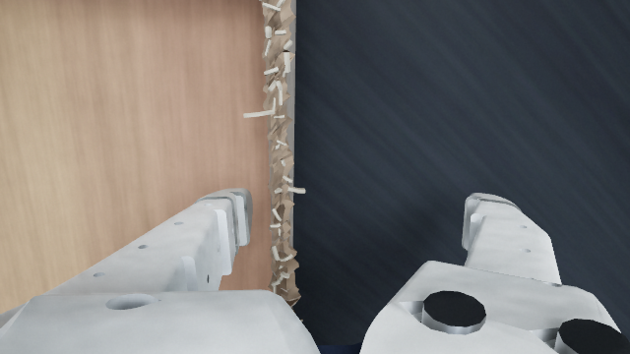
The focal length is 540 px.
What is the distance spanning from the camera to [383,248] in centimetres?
15.9

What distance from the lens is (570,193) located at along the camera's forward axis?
153 millimetres

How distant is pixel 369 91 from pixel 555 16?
0.163 ft

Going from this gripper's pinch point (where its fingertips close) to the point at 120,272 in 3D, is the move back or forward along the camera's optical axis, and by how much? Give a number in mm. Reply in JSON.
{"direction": "back", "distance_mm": 44}

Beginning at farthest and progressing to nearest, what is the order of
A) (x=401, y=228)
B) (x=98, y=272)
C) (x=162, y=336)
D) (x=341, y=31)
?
(x=401, y=228) → (x=341, y=31) → (x=98, y=272) → (x=162, y=336)

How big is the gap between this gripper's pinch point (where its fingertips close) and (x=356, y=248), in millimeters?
43

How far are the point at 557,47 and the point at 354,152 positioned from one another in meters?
0.058

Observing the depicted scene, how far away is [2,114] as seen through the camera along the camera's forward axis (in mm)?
133

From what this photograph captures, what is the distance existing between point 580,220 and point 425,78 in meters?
0.065

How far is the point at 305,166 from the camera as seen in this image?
0.148 m

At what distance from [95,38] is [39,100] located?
0.86 inches

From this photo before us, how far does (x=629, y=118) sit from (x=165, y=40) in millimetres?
123

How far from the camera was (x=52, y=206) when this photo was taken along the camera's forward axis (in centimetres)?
14.3

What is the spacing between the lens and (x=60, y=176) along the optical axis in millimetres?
140

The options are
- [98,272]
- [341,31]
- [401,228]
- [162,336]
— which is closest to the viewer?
[162,336]

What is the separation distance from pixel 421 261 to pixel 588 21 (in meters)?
0.079

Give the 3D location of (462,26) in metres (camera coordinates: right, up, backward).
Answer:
(0.037, 0.038, -0.134)

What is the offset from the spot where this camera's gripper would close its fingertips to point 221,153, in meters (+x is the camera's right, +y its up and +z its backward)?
(-0.023, 0.011, -0.017)

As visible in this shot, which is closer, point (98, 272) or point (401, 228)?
point (98, 272)

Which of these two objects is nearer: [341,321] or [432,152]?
[432,152]

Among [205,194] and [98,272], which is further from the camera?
[205,194]

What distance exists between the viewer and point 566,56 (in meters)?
0.138

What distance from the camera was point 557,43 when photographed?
137 mm

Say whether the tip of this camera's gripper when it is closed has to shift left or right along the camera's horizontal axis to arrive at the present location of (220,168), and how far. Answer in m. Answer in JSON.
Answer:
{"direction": "left", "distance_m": 0.024}

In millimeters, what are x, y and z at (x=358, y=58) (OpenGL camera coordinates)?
(11, 30, -137)

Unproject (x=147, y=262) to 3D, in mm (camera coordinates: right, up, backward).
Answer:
(-25, -13, -80)

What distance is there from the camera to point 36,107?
13.2 centimetres
